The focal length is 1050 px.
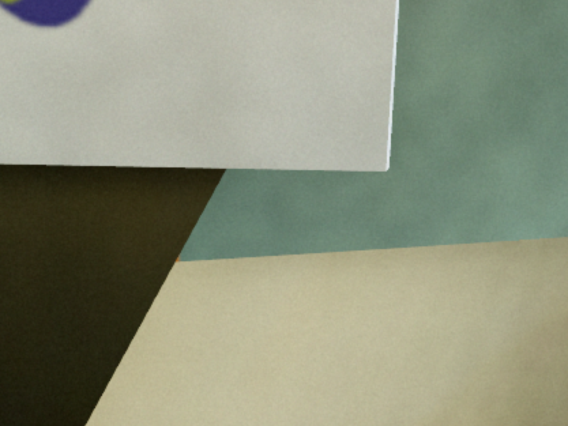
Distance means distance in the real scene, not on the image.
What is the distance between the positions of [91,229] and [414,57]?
0.067 m

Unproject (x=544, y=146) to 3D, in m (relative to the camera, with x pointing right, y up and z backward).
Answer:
(0.037, 0.010, -0.155)

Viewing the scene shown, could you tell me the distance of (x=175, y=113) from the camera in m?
0.091

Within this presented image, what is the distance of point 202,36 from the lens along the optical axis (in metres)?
0.090

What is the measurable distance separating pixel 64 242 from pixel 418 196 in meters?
0.069

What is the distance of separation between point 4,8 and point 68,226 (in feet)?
0.072

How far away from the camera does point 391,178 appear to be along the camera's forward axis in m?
0.154

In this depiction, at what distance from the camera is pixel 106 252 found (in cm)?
10.1

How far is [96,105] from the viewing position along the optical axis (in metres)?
0.091

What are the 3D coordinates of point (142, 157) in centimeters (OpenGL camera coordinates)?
(-1.2, 0.5, -9.2)

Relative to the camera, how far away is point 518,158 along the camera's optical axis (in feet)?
0.509

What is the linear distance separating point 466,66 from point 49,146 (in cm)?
7.8

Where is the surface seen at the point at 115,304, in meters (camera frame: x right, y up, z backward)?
(-0.016, -0.009, -0.102)

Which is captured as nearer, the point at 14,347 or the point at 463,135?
the point at 14,347

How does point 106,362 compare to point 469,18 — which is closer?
point 106,362

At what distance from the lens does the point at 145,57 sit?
0.090 meters

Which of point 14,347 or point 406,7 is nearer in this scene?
point 14,347

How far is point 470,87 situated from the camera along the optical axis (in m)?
0.152

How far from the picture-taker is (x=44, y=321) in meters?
0.101
